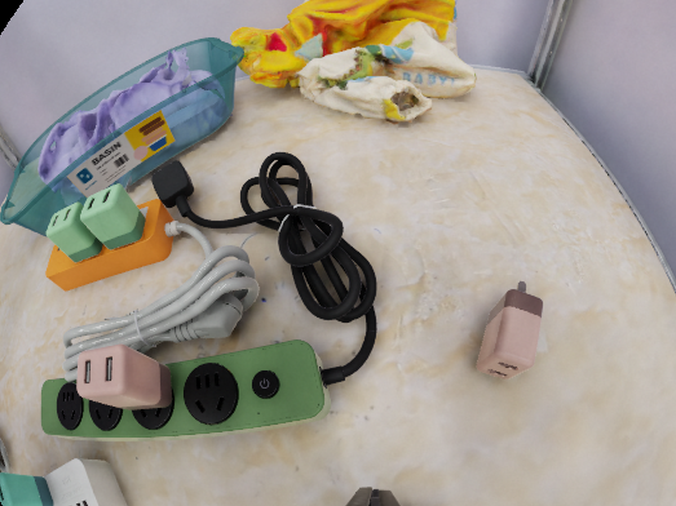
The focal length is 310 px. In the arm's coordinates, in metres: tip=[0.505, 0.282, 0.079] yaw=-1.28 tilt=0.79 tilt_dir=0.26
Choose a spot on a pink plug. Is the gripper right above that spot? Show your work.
Pink plug: at (509, 334)
Going straight down, the gripper lands at: (372, 459)
Offset right in the picture ~ 0.076 m
Offset up in the picture ~ 0.066 m
Picture right, in the arm's axes = (cos(yaw), sin(yaw)) = (cos(-1.28), sin(-1.28)) = (0.287, -0.958)
Picture up, in the arm's axes = (-sin(yaw), cos(yaw)) = (0.958, 0.287)
Move = offset right * picture right + offset up * picture up = 0.076 * (0.287, -0.958) + 0.066 * (0.958, 0.287) = (0.085, -0.054) m
Target = tip + move = (0.505, 0.282) + (0.085, -0.054) = (0.590, 0.228) m
Length of the move = sqrt(0.085**2 + (-0.054)**2) = 0.101 m
Lined up (within 0.02 m)? 0.101 >= 0.02, so no
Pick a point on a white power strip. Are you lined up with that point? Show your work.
White power strip: at (101, 476)
Going straight down, the gripper lands at: (372, 459)
Offset right in the picture ~ -0.192 m
Offset up in the picture ~ -0.051 m
Picture right, in the arm's axes = (cos(yaw), sin(yaw)) = (cos(-1.28), sin(-1.28)) = (0.287, -0.958)
Picture up, in the arm's axes = (-sin(yaw), cos(yaw)) = (0.958, 0.287)
Move = offset right * picture right + offset up * picture up = -0.192 * (0.287, -0.958) + (-0.051) * (0.958, 0.287) = (-0.104, 0.169) m
Target = tip + move = (0.505, 0.282) + (-0.104, 0.169) = (0.401, 0.451) m
Length of the move = sqrt((-0.104)**2 + 0.169**2) = 0.198 m
Lined up (within 0.02 m)? 0.198 >= 0.02, so no
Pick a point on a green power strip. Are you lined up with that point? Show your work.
Green power strip: at (295, 395)
Going straight down, the gripper lands at: (372, 459)
Offset right in the picture ~ -0.042 m
Offset up in the picture ~ 0.035 m
Picture right, in the arm's axes = (cos(yaw), sin(yaw)) = (cos(-1.28), sin(-1.28)) = (0.287, -0.958)
Picture up, in the arm's axes = (-sin(yaw), cos(yaw)) = (0.958, 0.287)
Move = offset right * picture right + offset up * picture up = -0.042 * (0.287, -0.958) + 0.035 * (0.958, 0.287) = (0.021, 0.050) m
Target = tip + move = (0.505, 0.282) + (0.021, 0.050) = (0.526, 0.332) m
Length of the move = sqrt(0.021**2 + 0.050**2) = 0.054 m
Lined up (within 0.02 m)? 0.054 >= 0.02, so no
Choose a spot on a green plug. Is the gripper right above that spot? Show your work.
Green plug: at (126, 226)
Going straight down, the gripper lands at: (372, 459)
Offset right in the picture ~ -0.192 m
Offset up in the picture ~ 0.135 m
Picture right, in the arm's axes = (cos(yaw), sin(yaw)) = (cos(-1.28), sin(-1.28)) = (0.287, -0.958)
Picture up, in the arm's axes = (-sin(yaw), cos(yaw)) = (0.958, 0.287)
Move = offset right * picture right + offset up * picture up = -0.192 * (0.287, -0.958) + 0.135 * (0.958, 0.287) = (0.074, 0.223) m
Target = tip + move = (0.505, 0.282) + (0.074, 0.223) = (0.579, 0.505) m
Length of the move = sqrt(0.074**2 + 0.223**2) = 0.235 m
Lined up (within 0.02 m)? 0.235 >= 0.02, so no
